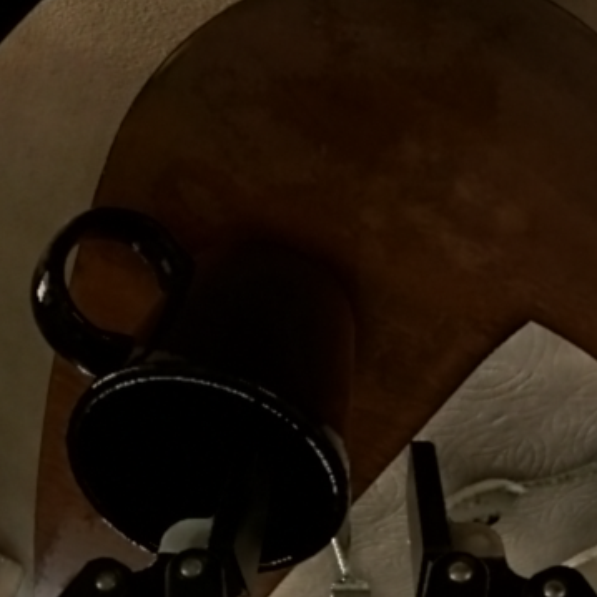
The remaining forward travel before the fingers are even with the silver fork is 82 mm.
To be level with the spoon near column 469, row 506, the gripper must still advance 80 mm.
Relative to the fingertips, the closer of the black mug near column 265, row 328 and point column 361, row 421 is the black mug.
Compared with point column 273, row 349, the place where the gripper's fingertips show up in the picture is lower.
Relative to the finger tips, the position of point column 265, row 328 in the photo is higher.
